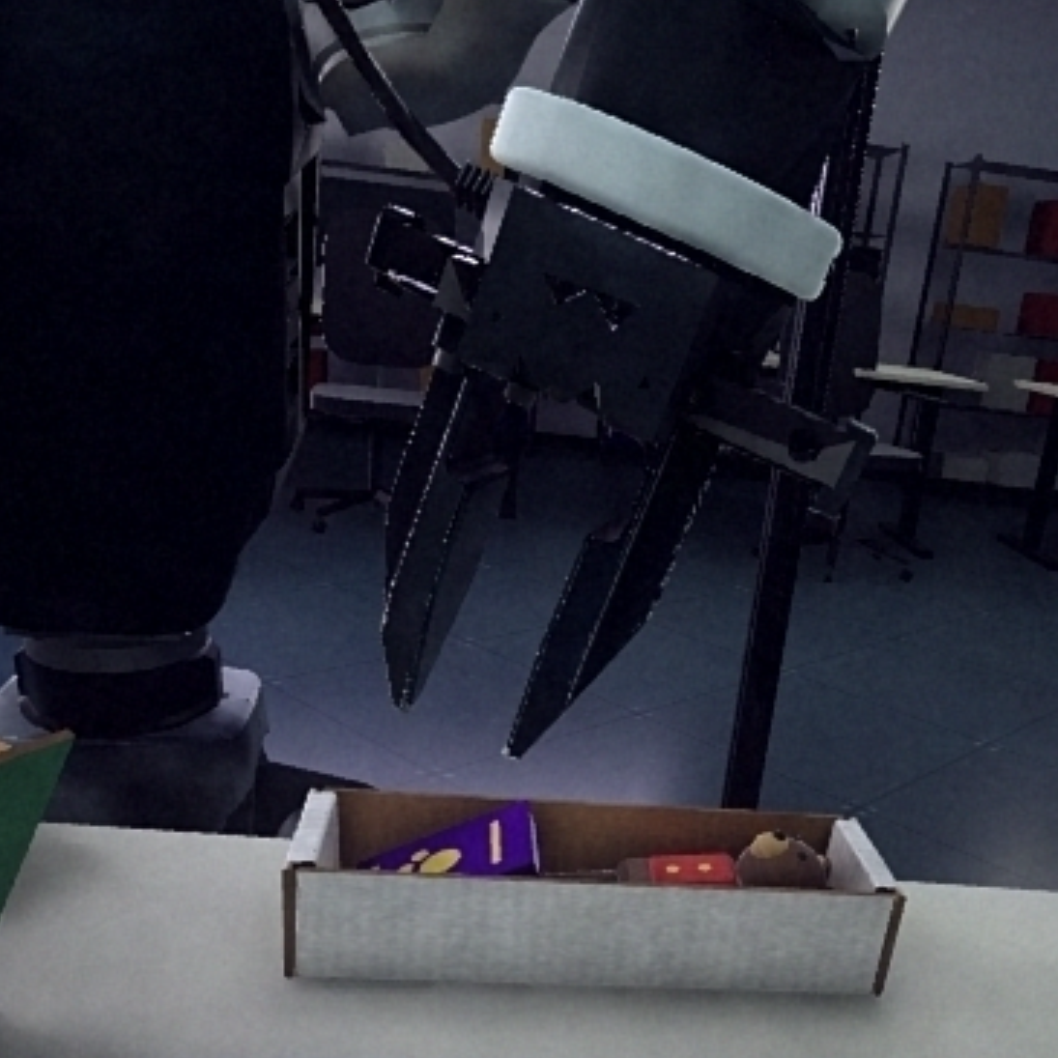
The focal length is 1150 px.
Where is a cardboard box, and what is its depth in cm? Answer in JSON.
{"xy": [352, 830], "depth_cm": 36.5}
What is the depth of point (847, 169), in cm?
120.8
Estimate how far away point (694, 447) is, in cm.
20.8
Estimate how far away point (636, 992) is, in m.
0.340
